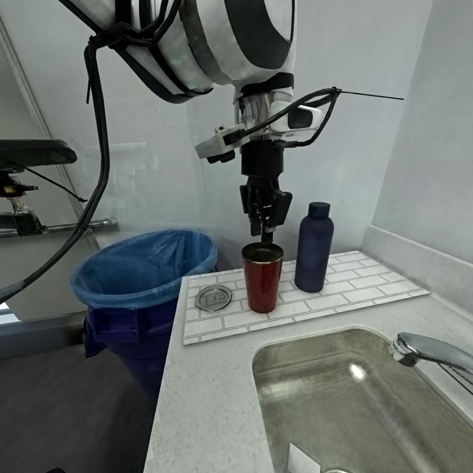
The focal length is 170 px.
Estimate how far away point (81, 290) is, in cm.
54.0
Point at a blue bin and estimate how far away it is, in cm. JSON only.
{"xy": [171, 257], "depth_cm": 103.4}
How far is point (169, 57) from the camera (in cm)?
18.4
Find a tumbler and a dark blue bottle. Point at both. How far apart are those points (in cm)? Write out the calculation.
Tumbler: pixel (265, 287), depth ≈ 35.2 cm
Dark blue bottle: pixel (314, 271), depth ≈ 41.0 cm
Gap across the image ≈ 12.7 cm
Depth gap = 41.0 - 35.2 = 5.8 cm
Straight-line distance = √(gap across the image² + depth gap²) = √(12.7² + 5.8²) = 14.0 cm
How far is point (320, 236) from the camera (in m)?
0.372
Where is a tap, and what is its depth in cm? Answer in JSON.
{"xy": [407, 347], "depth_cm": 17.1}
